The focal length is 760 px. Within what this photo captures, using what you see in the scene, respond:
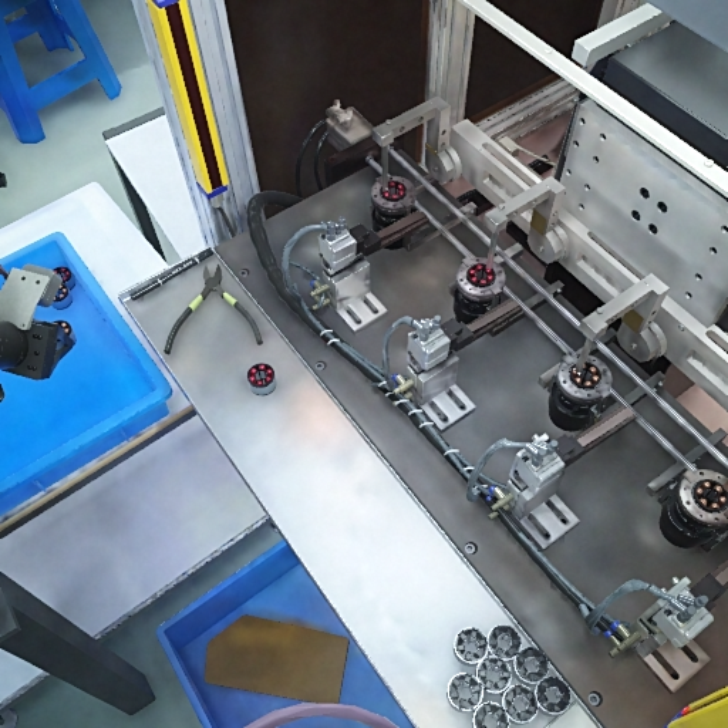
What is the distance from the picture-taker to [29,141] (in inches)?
96.20

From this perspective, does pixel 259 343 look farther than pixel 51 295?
Yes

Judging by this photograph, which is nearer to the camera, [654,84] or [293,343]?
[654,84]

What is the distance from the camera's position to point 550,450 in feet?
2.433

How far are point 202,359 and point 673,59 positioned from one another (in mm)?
658

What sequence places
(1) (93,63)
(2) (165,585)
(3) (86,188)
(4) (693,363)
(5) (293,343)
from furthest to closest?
(1) (93,63) > (2) (165,585) > (3) (86,188) > (5) (293,343) > (4) (693,363)

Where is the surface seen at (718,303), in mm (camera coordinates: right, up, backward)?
(383, 65, -826)

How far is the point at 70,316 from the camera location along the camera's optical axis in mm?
1225

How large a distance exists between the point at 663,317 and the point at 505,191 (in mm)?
287

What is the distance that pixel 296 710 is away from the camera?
372 millimetres

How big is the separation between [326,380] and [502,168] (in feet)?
1.187

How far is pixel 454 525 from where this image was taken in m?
0.873

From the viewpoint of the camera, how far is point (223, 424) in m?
0.967

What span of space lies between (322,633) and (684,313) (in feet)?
3.485

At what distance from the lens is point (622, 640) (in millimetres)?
787

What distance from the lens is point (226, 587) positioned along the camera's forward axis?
60.24 inches

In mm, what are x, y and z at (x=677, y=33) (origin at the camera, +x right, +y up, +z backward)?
(330, 348, -804)
